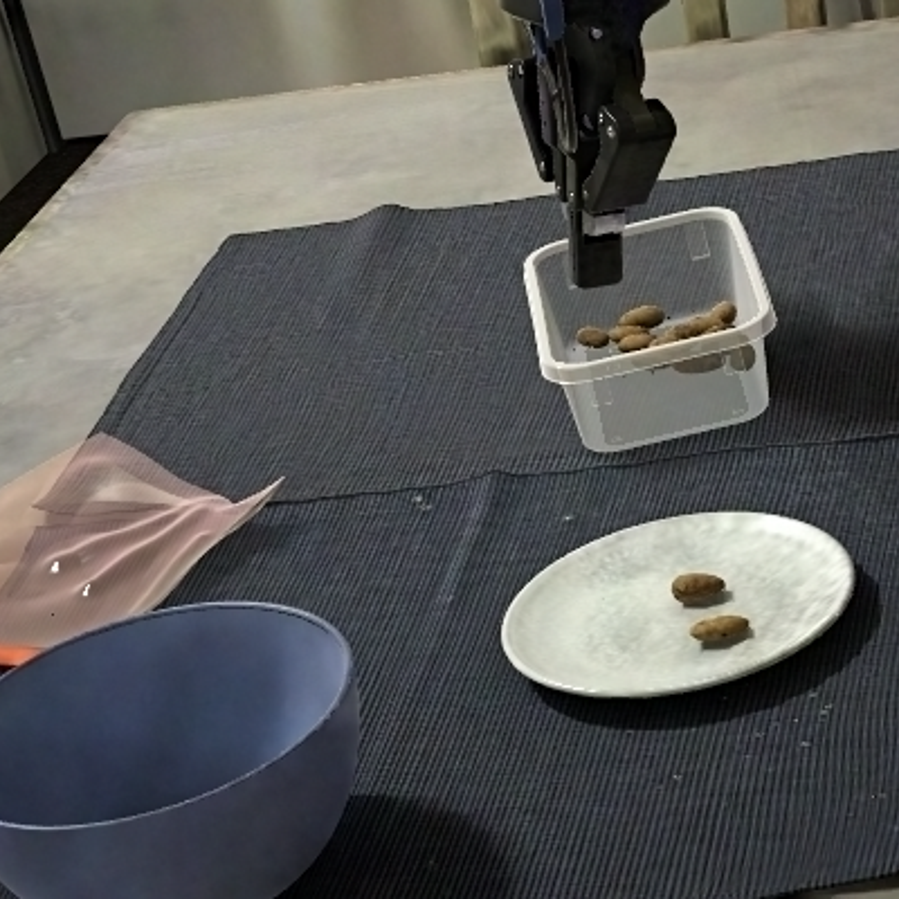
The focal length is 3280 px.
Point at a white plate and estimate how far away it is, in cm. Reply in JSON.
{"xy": [598, 603], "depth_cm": 129.7}
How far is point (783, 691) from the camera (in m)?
1.218
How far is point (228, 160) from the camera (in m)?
1.890
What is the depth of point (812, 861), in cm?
111.2
